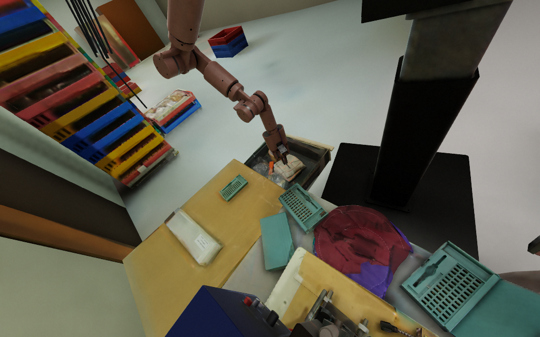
The real-world length of the teal grid type tray at (310, 224) comes to approximately 12.1 centimeters.
A grasp on the teal grid type tray at (310, 224) requires a jaw opening of about 6.8 centimeters.
The real-world distance between the small teal type holder at (233, 190) and the teal grid type tray at (310, 224) is approximately 41.3 centimeters.
The z-distance from the camera to the teal grid type tray at (310, 224) is 41.6 centimeters.
